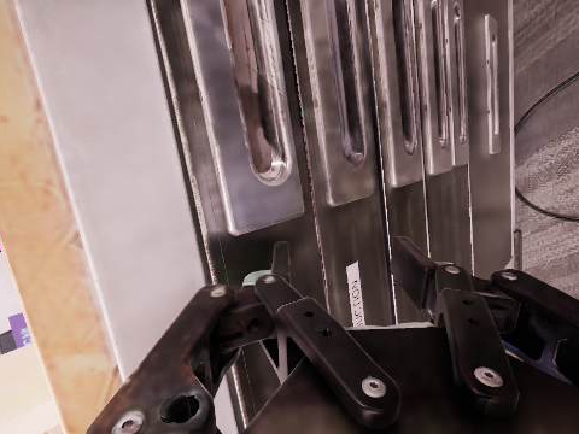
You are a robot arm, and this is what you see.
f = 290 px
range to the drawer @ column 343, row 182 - 19.5 cm
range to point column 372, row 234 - 22.7 cm
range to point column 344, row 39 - 20.1 cm
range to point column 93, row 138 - 10.7 cm
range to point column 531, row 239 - 69.6 cm
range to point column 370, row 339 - 8.2 cm
